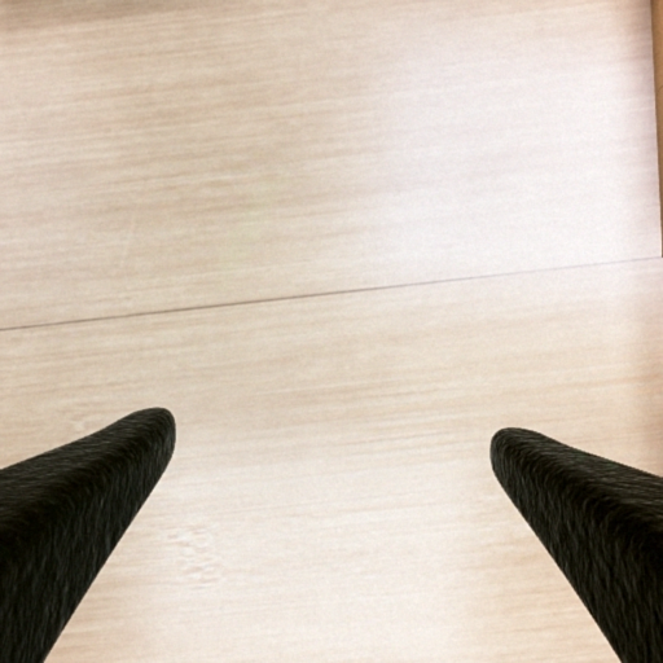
[request] Find the distance between point (571, 527) and the camera. Answer in cm. Leave out the unit.
[reply] 8.8
[request] distance camera point (13, 119)
Answer in cm. Leave out the unit.
[reply] 20.9
[request] What depth would a depth sensor at the camera report for point (293, 592), in cm? Leave out the unit.
[reply] 22.9
